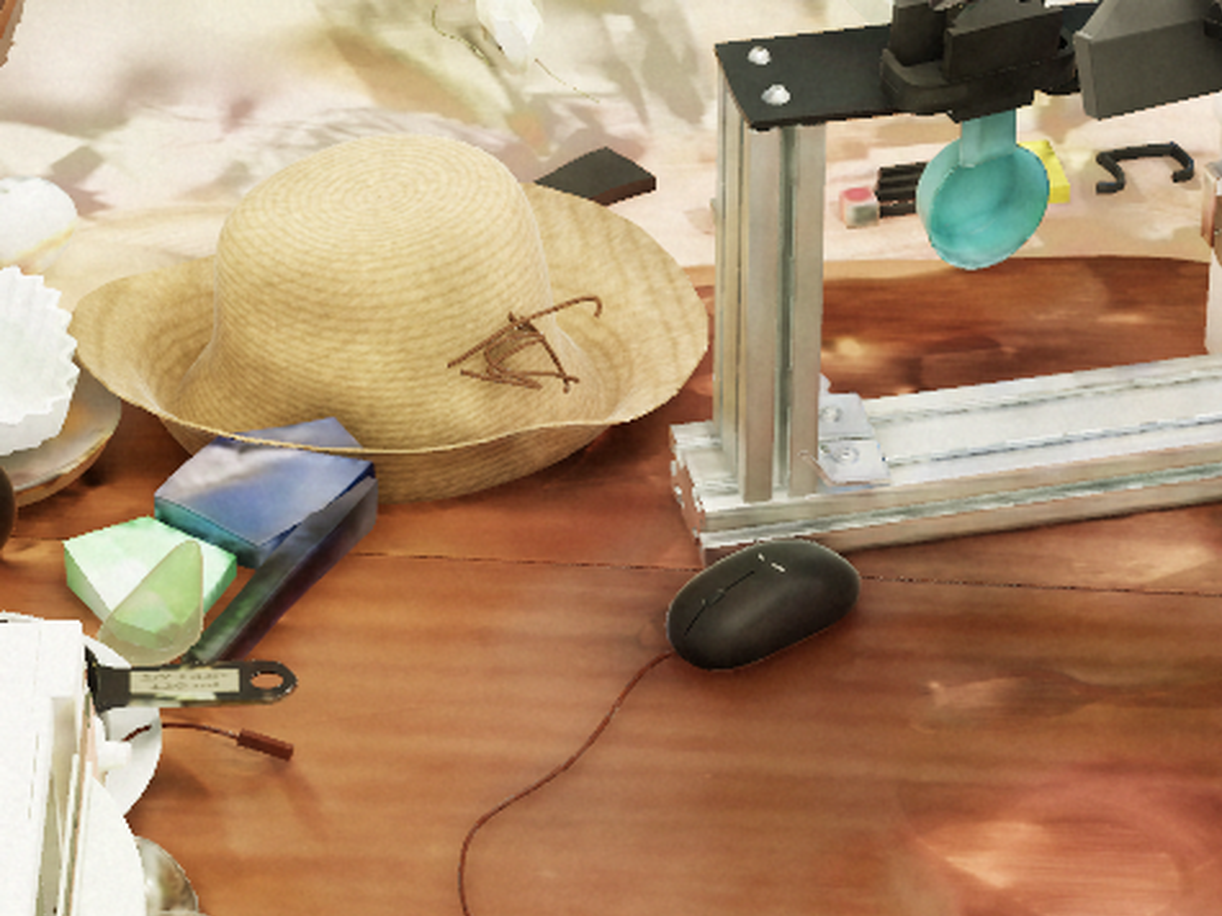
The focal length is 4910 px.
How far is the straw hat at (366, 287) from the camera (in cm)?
265.0
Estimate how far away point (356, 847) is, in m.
2.346
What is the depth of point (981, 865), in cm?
235.2
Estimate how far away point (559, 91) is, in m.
2.926
